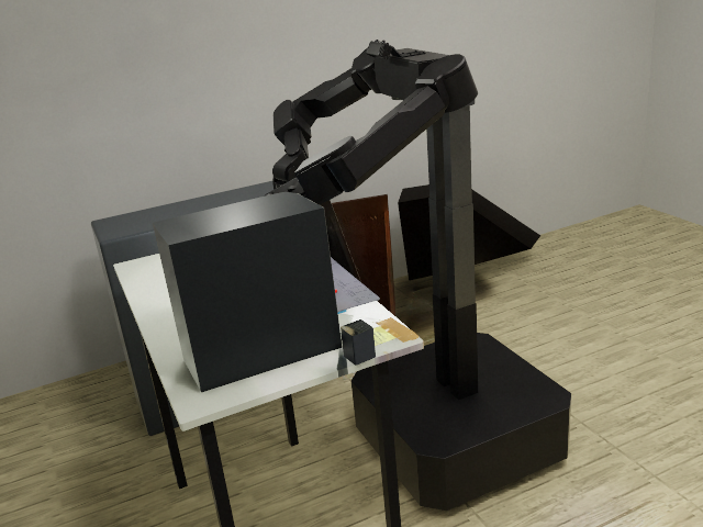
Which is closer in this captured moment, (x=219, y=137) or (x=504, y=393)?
(x=504, y=393)

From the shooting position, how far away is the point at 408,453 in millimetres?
2264

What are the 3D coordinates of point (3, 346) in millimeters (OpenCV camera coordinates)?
(-1517, 362, 3096)

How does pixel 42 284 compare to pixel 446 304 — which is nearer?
pixel 446 304

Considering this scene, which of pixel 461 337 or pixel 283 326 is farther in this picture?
pixel 461 337

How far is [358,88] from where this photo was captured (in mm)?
2199

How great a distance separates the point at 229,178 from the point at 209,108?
33.6cm

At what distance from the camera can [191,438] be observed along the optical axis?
9.105ft

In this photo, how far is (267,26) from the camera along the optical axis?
123.65 inches

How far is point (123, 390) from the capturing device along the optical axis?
10.288 feet

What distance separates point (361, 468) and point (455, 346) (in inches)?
22.68

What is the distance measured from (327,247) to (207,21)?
182.9 centimetres

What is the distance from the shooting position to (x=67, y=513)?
2.456 metres

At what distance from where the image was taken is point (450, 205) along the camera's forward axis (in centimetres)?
215.8

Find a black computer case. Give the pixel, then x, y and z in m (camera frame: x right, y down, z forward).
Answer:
[260, 282], at (-0.198, 0.042, 1.547)

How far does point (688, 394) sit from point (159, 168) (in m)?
2.374

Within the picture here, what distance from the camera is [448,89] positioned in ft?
5.893

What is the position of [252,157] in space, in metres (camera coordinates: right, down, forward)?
(-0.464, -0.495, 3.312)
